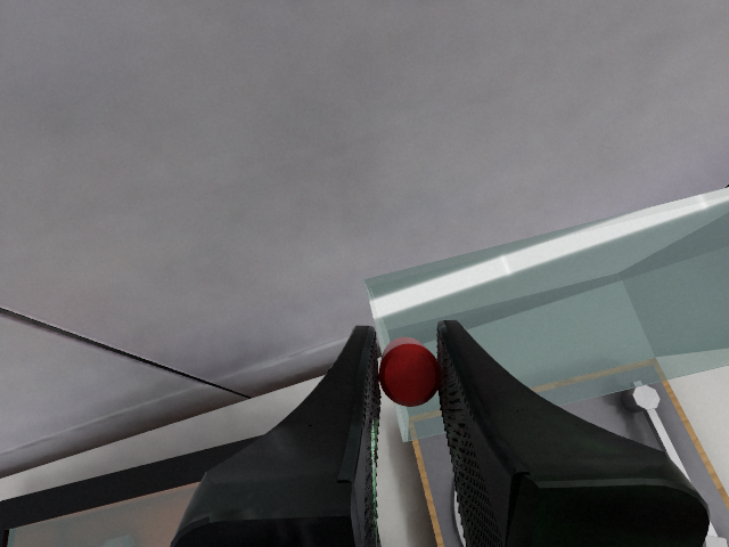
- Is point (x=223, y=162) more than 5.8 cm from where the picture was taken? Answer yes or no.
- Yes.
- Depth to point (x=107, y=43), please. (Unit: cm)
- Roughly 9.2 cm.
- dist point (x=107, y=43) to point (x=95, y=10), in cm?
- Roughly 0.7 cm.
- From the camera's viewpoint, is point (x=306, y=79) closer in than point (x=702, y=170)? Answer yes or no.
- Yes.
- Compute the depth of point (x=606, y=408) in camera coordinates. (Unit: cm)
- Roughly 26.0 cm.
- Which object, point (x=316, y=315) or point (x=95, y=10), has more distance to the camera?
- Point (x=316, y=315).
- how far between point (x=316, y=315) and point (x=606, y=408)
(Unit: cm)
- Roughly 19.4 cm.
